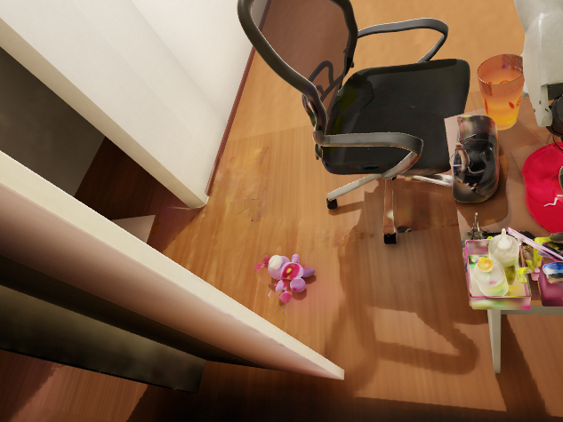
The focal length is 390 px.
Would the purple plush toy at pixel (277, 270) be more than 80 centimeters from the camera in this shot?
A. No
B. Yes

B.

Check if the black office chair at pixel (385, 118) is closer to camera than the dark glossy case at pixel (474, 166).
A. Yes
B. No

B.

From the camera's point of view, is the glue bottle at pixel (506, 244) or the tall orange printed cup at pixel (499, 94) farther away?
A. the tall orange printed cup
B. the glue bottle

A.

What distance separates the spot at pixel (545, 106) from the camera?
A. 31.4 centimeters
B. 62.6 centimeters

B.

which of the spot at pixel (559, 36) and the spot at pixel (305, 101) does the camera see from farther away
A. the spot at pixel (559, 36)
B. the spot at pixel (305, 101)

B.

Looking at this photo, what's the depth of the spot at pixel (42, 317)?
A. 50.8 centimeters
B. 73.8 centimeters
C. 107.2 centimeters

C.

